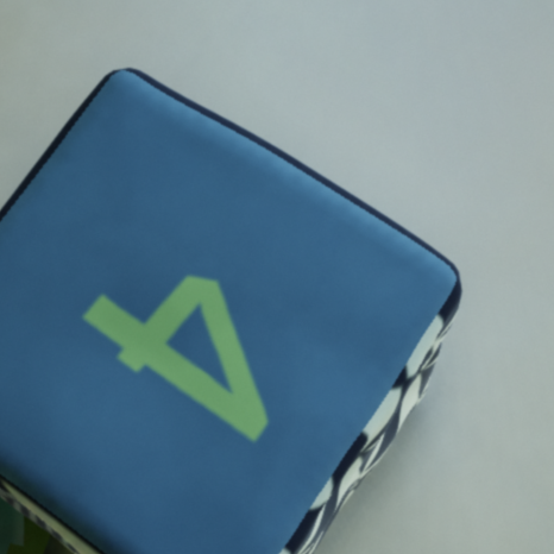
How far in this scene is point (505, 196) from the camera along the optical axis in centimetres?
40.3

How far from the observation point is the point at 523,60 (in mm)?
411

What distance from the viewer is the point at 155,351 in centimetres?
31.0

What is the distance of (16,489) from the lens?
1.010 ft

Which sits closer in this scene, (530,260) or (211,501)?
(211,501)

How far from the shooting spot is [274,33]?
0.413m

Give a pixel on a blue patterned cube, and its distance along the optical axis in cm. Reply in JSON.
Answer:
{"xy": [258, 341], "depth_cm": 31.0}

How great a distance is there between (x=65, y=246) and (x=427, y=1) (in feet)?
0.452

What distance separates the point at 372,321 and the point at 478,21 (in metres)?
0.126

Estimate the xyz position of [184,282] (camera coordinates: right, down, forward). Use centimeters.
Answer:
(-1.6, 0.1, 31.2)

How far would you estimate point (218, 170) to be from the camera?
0.317 metres

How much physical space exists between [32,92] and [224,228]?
112mm

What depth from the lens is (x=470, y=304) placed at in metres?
0.397

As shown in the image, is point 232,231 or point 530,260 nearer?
point 232,231

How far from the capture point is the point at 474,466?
388mm

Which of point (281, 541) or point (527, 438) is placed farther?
point (527, 438)

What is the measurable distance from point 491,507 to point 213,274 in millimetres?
108

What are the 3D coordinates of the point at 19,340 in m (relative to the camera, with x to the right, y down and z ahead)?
(-0.046, 0.011, 0.311)
